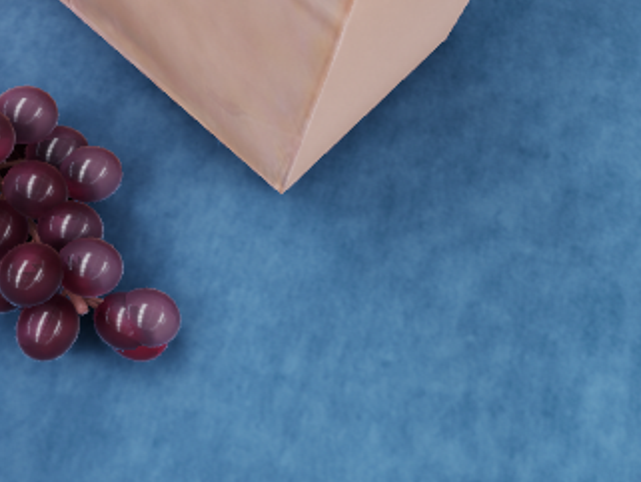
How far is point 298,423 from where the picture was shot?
0.303 m

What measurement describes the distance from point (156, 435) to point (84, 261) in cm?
6.8

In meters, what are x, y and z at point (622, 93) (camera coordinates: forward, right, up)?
(0.380, 0.132, 0.065)

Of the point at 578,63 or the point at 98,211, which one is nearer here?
the point at 98,211

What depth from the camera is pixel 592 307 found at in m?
0.339

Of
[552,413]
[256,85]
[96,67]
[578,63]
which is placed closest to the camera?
[256,85]

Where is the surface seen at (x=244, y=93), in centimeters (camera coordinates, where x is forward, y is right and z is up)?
(30.0, -2.7, 5.3)

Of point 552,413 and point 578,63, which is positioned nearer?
point 552,413

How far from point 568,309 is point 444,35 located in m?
0.126

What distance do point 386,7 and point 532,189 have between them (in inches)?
5.04

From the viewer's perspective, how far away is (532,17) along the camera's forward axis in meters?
0.389

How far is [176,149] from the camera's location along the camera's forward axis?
0.337 metres

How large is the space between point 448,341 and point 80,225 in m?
0.143

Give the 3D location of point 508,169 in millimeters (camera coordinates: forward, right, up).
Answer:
(357, 78, 30)

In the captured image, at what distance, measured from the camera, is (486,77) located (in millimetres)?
372

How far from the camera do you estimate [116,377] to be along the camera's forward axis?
0.981 ft

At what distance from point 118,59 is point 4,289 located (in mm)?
125

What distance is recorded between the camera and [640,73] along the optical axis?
0.386 metres

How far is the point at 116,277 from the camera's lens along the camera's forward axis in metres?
0.280

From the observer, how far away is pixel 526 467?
0.311 m

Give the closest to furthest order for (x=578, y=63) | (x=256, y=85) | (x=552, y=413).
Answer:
1. (x=256, y=85)
2. (x=552, y=413)
3. (x=578, y=63)

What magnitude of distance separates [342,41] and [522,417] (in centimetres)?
15.8
